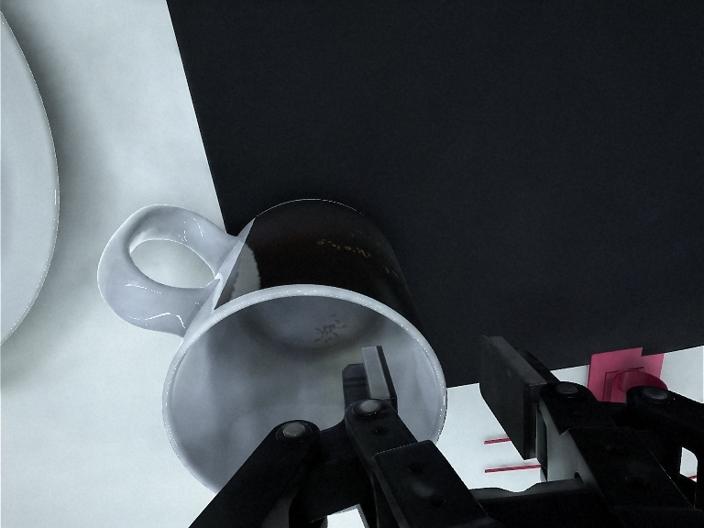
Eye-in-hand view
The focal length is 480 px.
* **lens-to-point (220,8) distance (cm):** 19
* **direct distance point (220,8)–point (21,456) (cm):** 26
* **nearest pick (point (451,407), point (371,503)):** point (371,503)
* **real distance point (65,487) to point (371,503) (cm):** 26
